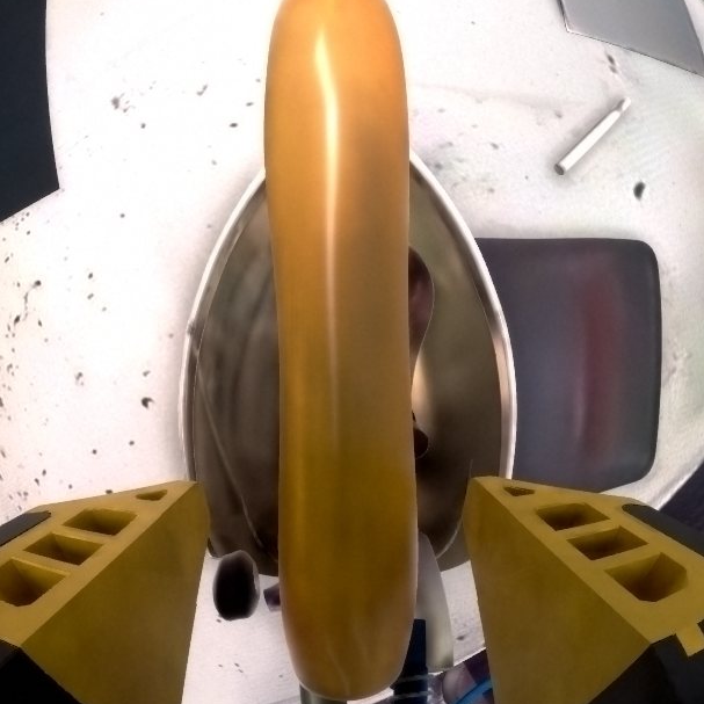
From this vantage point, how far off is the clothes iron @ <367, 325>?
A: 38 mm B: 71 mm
B: 71 mm
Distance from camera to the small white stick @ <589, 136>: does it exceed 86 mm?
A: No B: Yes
B: Yes
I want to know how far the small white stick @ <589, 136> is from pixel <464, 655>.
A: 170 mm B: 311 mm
B: 311 mm
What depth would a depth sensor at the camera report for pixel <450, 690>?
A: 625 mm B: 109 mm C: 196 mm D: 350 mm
A: 625 mm
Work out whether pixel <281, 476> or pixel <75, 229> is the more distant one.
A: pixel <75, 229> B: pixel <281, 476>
A: pixel <75, 229>
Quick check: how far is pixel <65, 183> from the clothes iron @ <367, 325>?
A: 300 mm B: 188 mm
B: 188 mm
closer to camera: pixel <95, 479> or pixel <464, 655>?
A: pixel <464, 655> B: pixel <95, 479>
B: pixel <95, 479>
